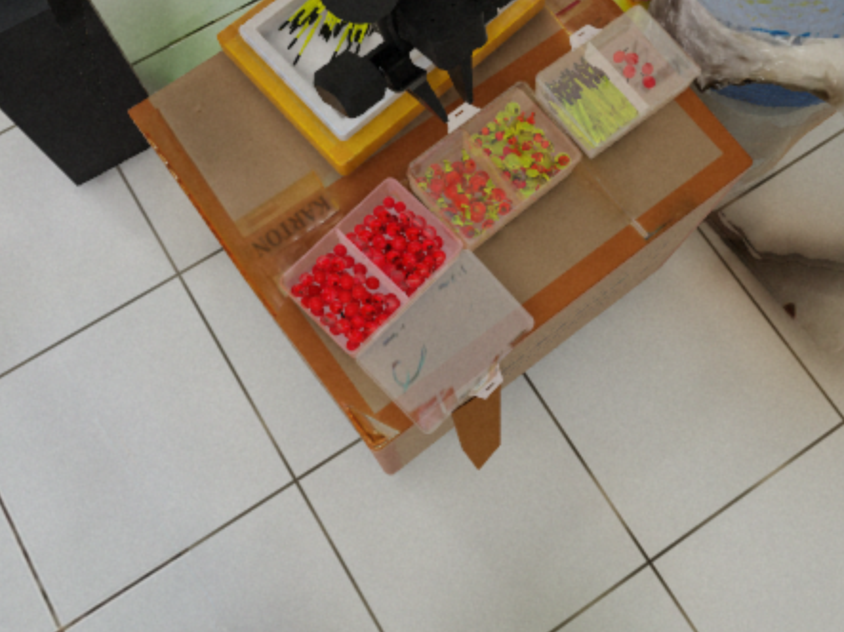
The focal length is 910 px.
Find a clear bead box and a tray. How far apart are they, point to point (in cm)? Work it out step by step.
Clear bead box: at (429, 377), depth ≈ 77.2 cm
Tray: at (292, 98), depth ≈ 83.8 cm
Offset across the image ≈ 27.7 cm
Depth offset = 83.8 - 77.2 = 6.6 cm
Distance = √(offset across the image² + depth offset²) = √(27.7² + 6.6²) = 28.5 cm
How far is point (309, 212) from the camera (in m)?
0.830
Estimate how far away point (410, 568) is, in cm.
106.0
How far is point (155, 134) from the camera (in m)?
0.852
